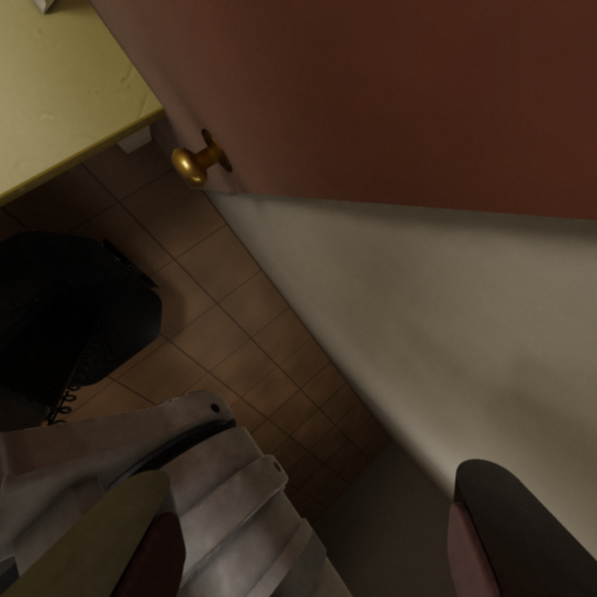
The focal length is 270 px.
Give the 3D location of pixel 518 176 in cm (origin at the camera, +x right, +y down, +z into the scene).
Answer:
(7.8, -4.2, 8.4)

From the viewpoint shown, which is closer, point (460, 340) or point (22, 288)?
point (460, 340)

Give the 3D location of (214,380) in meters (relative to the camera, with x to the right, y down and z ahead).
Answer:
(-0.458, 0.494, 1.679)

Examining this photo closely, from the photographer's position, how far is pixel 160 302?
1.167 metres

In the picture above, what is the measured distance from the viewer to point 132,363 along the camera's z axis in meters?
1.469

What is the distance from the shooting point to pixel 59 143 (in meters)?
0.509

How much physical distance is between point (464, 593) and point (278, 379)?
1.860 m

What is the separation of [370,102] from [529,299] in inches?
6.17

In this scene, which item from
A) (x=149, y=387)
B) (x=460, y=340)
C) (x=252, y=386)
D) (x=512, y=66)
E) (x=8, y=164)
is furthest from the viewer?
(x=252, y=386)

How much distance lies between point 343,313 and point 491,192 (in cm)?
54.9

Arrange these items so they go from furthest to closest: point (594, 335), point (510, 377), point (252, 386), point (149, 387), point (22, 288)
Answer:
1. point (252, 386)
2. point (149, 387)
3. point (22, 288)
4. point (510, 377)
5. point (594, 335)

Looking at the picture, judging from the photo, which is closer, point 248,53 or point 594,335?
point 594,335

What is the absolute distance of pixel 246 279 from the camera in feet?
5.081

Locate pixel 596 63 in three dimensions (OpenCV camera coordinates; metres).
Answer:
(0.071, -0.055, 0.055)

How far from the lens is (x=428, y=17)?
0.263 feet

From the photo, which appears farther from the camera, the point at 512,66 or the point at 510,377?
the point at 510,377

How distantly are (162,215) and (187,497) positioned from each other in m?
1.345

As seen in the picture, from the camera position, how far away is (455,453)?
64.8 centimetres

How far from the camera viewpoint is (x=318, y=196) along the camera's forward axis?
23.0 cm

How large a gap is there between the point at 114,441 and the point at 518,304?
0.852 feet

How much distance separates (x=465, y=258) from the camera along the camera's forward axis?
0.612 ft

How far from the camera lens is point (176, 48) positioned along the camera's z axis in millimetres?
280

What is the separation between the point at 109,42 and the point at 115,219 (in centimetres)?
88.4
